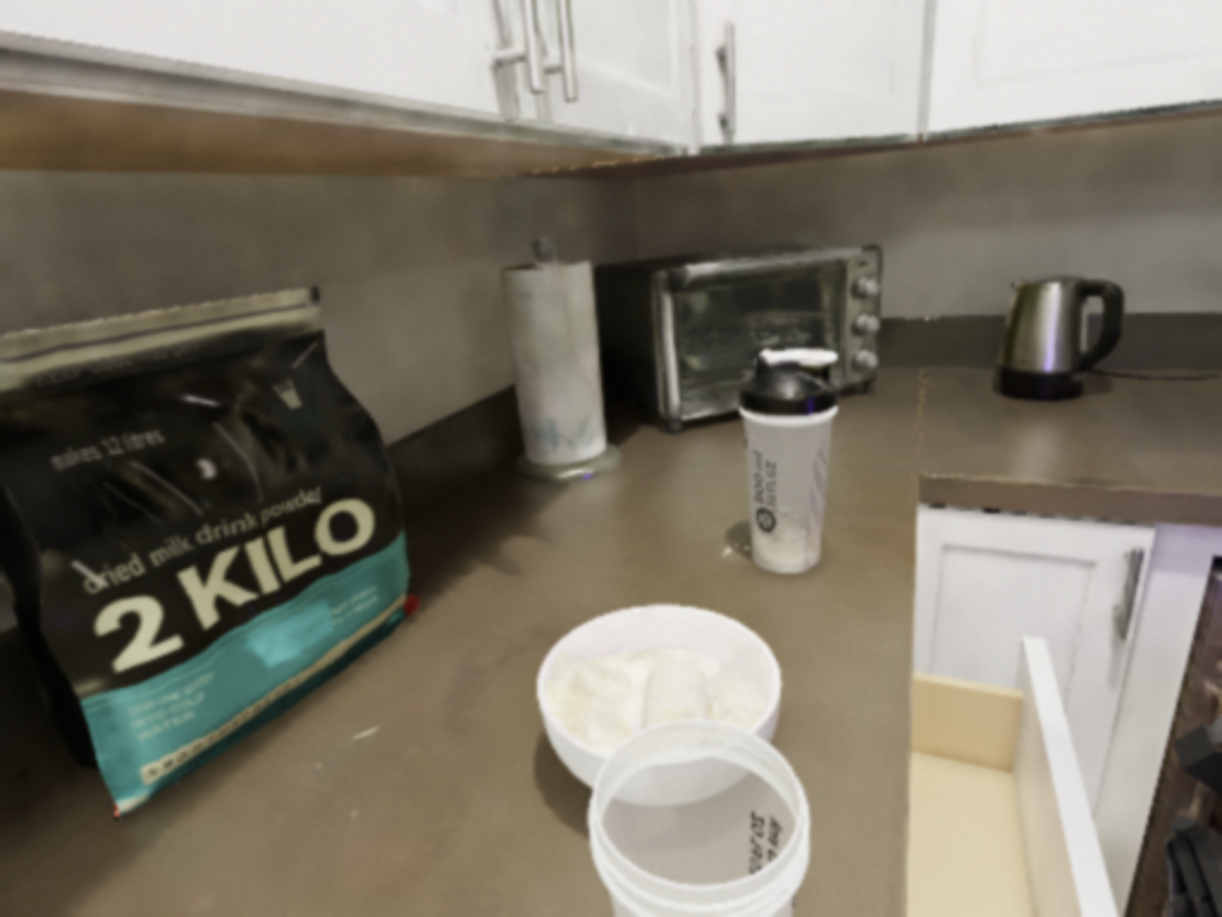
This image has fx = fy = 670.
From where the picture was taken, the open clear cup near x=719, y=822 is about thirty-four centimetres away.
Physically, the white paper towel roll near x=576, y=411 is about twenty-eight centimetres in length.
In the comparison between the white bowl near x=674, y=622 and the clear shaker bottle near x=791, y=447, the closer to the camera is the white bowl.
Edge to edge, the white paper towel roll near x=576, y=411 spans twelve centimetres.
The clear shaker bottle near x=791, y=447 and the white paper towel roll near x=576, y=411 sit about forty centimetres from each other.
